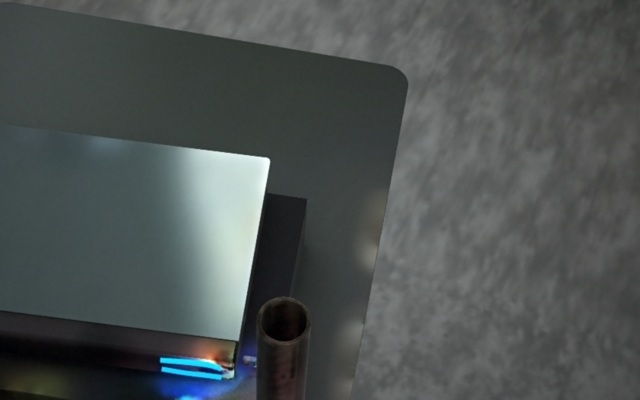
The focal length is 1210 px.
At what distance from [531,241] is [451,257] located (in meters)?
0.186

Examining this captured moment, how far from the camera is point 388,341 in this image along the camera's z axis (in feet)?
8.123

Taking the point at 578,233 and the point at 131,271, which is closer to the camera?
the point at 131,271

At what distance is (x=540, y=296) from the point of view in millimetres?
2560

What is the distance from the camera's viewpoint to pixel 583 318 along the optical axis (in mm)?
2532

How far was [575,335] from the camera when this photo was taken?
8.221ft

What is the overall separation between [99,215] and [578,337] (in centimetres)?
143.3

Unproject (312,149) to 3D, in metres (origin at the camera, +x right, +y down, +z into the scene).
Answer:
(-0.010, -0.066, 1.575)

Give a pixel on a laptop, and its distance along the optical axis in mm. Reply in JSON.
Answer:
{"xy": [117, 261], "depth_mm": 1297}

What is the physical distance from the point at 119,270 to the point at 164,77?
41.9 centimetres

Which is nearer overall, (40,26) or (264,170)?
(264,170)

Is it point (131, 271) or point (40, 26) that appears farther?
point (40, 26)

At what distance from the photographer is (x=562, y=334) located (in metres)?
2.505

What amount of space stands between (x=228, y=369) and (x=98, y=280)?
0.562 feet

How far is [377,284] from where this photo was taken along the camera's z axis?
2559mm

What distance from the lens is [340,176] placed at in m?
1.552

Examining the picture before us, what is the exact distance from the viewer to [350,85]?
1643mm

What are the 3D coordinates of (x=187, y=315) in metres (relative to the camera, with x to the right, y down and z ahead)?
(-0.139, 0.120, 1.265)
